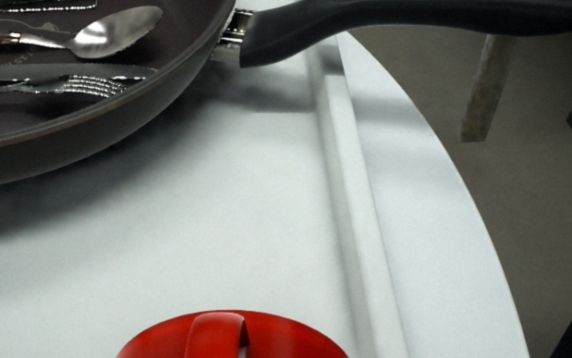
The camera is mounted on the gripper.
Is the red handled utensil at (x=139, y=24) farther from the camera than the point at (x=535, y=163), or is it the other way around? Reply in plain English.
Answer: My answer is the point at (x=535, y=163).
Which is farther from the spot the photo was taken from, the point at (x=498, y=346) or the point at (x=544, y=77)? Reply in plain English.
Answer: The point at (x=544, y=77) is further away.
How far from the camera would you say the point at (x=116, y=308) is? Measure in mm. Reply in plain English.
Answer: Approximately 287mm.
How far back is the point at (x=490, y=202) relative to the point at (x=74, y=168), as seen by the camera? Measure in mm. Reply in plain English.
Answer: Depth difference is 1004mm.
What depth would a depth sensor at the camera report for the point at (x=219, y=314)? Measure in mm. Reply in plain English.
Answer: Looks like 163mm.
